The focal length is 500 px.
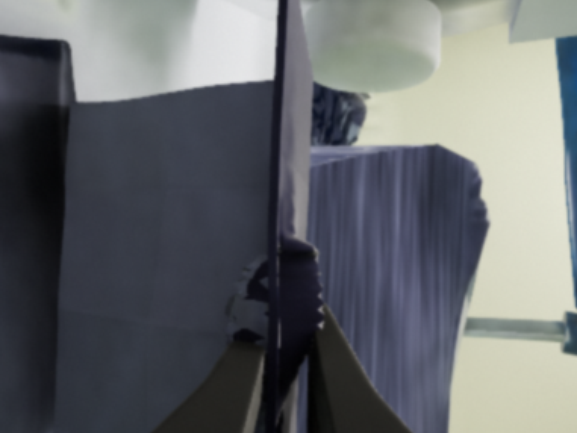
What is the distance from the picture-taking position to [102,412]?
154 millimetres

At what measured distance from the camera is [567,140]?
389mm

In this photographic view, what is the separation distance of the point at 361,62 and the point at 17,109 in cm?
13.4

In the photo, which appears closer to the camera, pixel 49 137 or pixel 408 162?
pixel 49 137

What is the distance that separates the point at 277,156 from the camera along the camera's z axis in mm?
88

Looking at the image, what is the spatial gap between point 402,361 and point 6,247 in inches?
9.89

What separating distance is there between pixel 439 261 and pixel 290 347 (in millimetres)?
296

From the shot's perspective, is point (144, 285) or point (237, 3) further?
point (237, 3)

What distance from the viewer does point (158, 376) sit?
0.141m

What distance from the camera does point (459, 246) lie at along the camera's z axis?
37.8cm

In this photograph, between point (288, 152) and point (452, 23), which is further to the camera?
point (452, 23)

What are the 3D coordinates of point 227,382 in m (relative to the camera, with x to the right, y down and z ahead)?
(-0.009, 0.024, 0.075)

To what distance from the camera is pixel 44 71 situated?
168 mm

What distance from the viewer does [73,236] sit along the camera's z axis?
16.6 cm

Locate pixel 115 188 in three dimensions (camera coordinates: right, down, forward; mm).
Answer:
(-55, -9, 158)

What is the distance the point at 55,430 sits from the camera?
0.167 meters

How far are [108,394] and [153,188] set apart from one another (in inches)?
2.46
